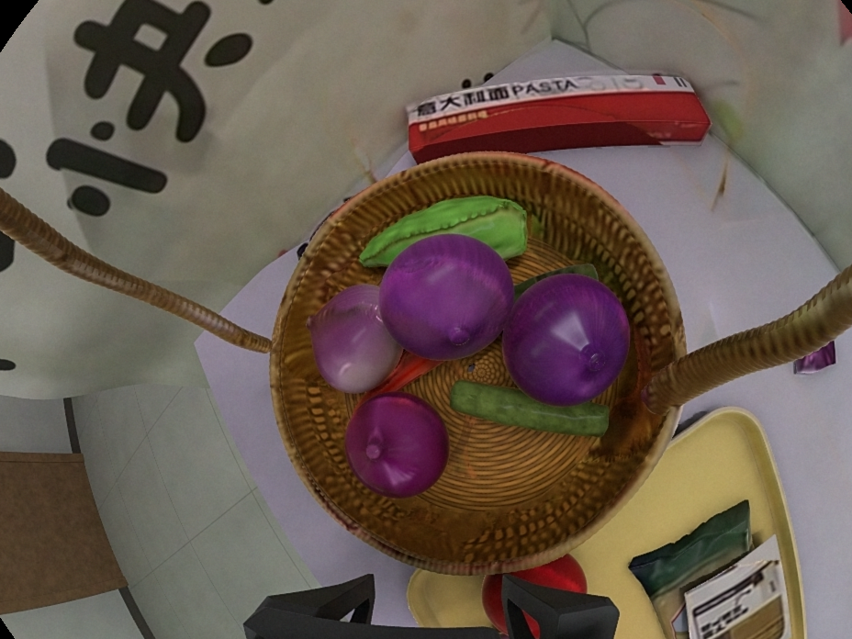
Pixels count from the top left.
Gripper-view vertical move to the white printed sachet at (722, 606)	Down.
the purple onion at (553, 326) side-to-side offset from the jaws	2.4 inches to the right.
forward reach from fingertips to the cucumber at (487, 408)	3.1 inches.
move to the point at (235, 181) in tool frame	6.2 inches to the left, then 9.8 inches up, then 2.2 inches forward.
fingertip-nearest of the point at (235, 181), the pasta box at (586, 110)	The point at (235, 181).
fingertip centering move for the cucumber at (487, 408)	1.3 inches to the right, then 3.3 inches up.
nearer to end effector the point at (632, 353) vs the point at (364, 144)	The point at (632, 353).
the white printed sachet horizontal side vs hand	Right.
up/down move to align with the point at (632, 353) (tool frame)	4.6 inches up.
